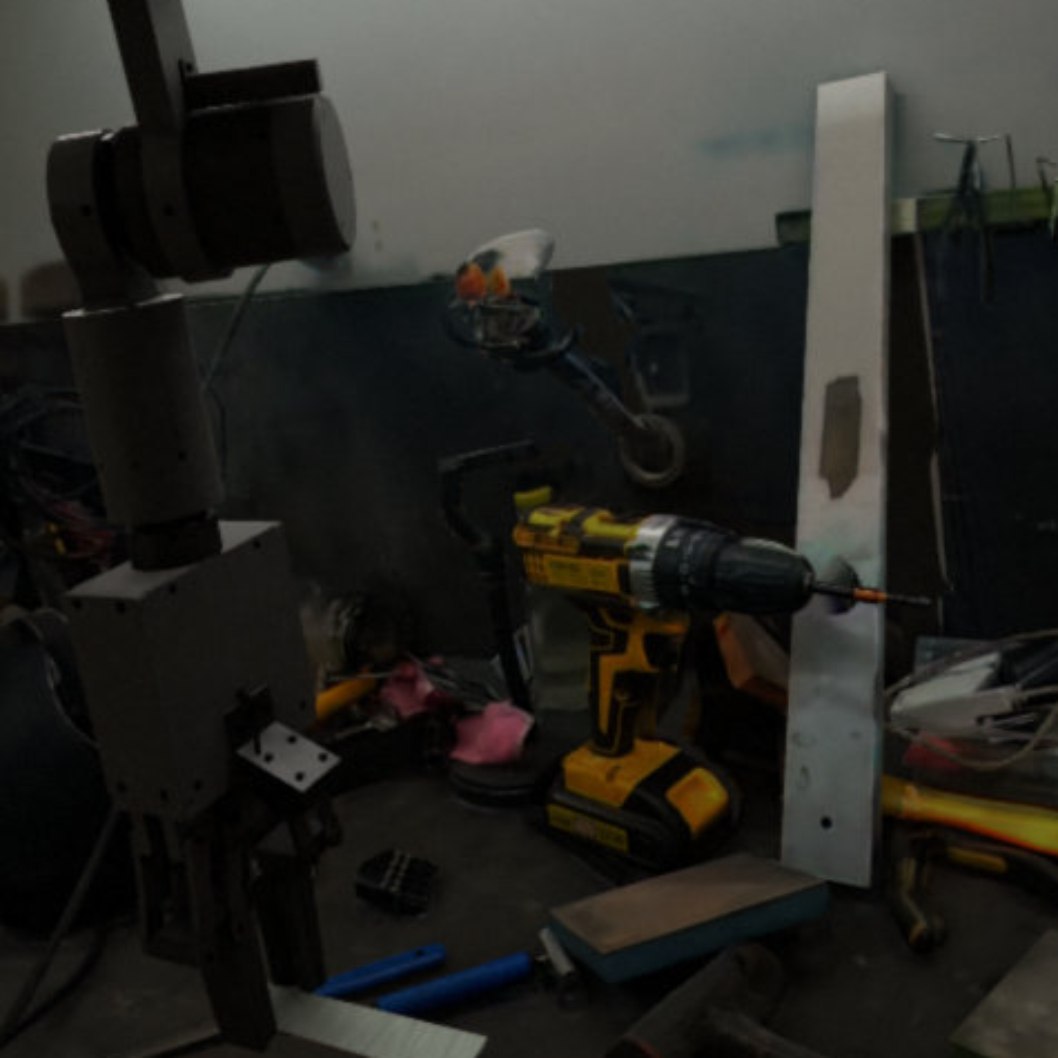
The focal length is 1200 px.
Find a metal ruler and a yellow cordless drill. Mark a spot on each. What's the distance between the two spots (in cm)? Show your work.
Metal ruler: at (843, 542), depth ≈ 68.7 cm
Yellow cordless drill: at (651, 814), depth ≈ 69.9 cm
Gap across the image ≈ 19.3 cm
Depth gap = 69.9 − 68.7 = 1.2 cm
Total distance = √(gap across the image² + depth gap²) = √(19.3² + 1.2²) = 19.3 cm
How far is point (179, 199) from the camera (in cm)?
42.4
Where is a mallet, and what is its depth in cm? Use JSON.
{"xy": [684, 1043], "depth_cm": 52.0}
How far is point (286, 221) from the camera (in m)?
0.430
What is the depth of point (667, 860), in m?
0.691
